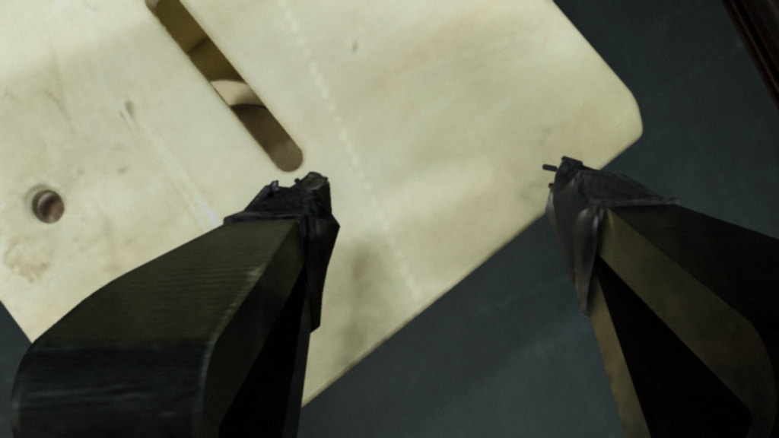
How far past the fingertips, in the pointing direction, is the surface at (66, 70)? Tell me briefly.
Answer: That'd be 4.4 centimetres.
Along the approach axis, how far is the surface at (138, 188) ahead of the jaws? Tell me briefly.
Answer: About 2.4 centimetres, forward only.
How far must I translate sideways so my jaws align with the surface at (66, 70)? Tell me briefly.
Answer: Maybe 8.9 centimetres left.
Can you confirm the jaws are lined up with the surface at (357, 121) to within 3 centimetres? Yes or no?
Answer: yes
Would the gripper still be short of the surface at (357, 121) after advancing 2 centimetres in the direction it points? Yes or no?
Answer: yes
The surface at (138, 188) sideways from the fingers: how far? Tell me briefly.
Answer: 7.1 centimetres left.
